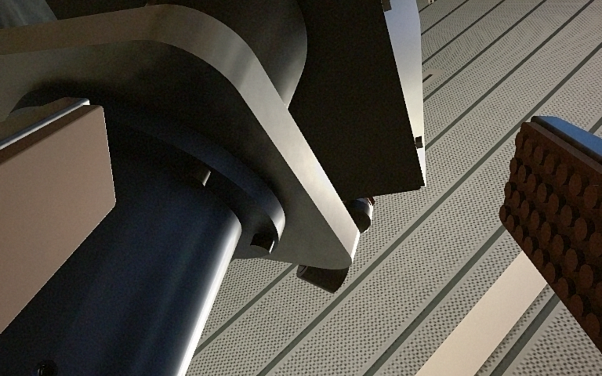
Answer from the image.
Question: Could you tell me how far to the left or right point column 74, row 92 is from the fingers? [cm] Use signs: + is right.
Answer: -8

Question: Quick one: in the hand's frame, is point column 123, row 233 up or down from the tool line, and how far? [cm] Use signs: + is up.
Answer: -5

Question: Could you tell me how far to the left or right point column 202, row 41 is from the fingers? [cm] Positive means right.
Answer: -3

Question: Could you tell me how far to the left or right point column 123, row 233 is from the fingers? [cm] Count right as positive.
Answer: -7

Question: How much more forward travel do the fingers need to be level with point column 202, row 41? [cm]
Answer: 4

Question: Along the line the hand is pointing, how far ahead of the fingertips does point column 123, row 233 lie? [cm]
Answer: 5

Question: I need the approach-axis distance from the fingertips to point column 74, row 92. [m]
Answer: 0.07

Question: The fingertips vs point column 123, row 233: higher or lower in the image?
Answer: higher

